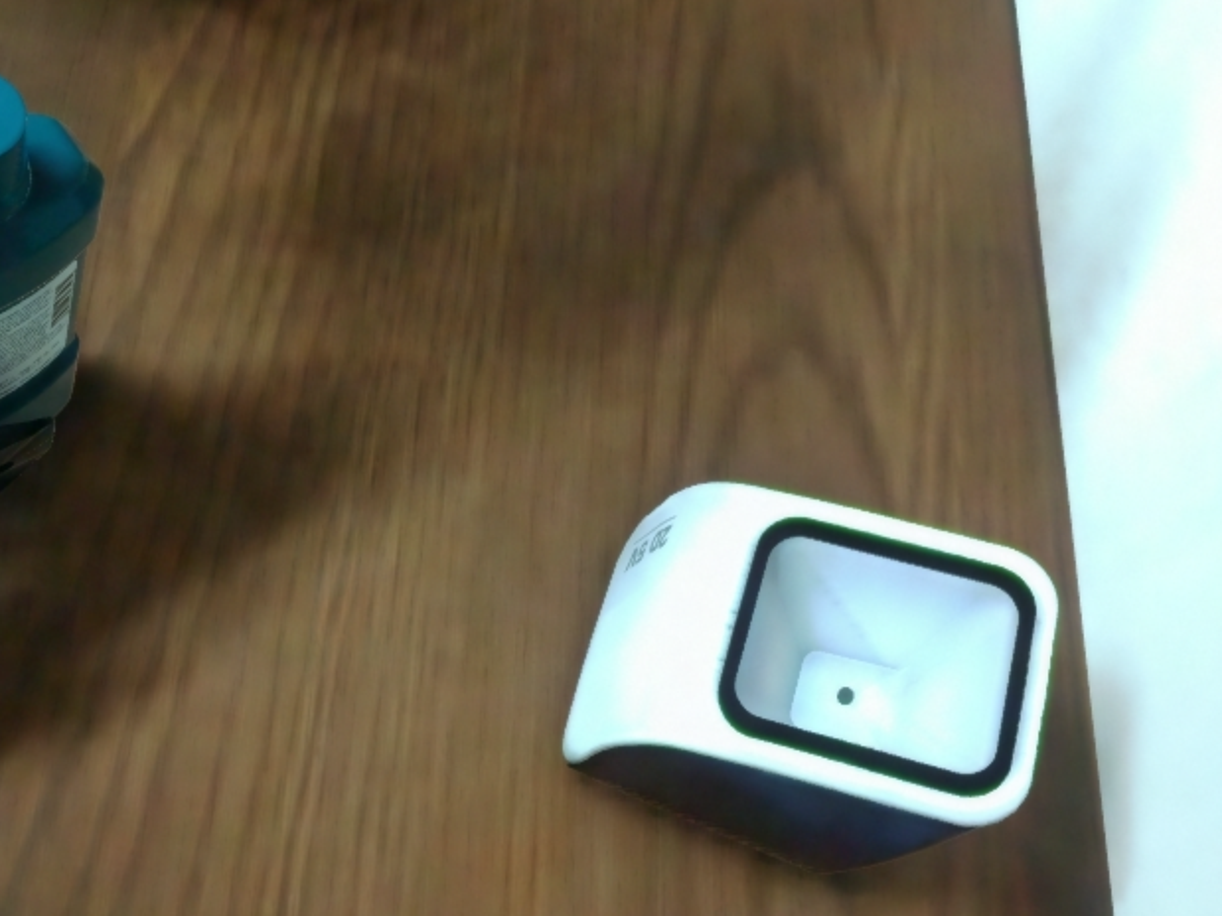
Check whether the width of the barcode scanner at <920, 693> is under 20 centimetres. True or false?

true

